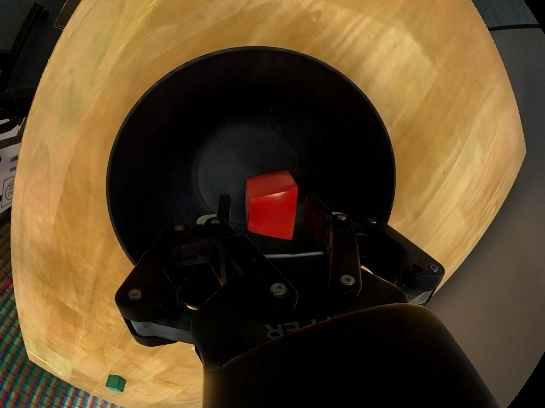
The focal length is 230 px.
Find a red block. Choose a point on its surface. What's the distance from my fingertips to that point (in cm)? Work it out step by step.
Where the fingertips would meet: pixel (267, 203), depth ≈ 17.2 cm
Red block: pixel (275, 220), depth ≈ 15.1 cm
Forward = object depth - fingertip depth = 15.1 - 17.2 = -2.1 cm
Right of the fingertips ≈ 0.4 cm
Down from the fingertips ≈ 1.0 cm
Distance = √(forward² + right² + down²) = √((-2.1)² + 0.4² + 1.0²) = 2.4 cm
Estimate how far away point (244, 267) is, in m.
0.082
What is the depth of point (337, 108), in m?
0.131
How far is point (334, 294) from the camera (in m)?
0.072
